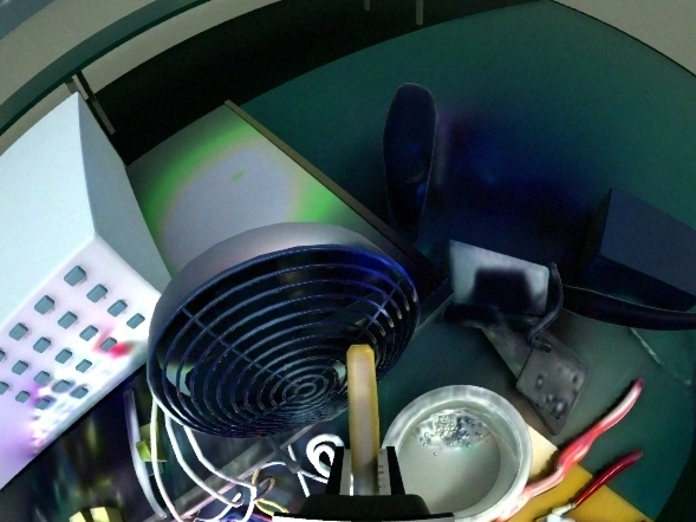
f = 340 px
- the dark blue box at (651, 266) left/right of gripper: Right
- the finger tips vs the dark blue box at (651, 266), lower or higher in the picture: Lower
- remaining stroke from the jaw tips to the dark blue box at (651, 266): 132 mm
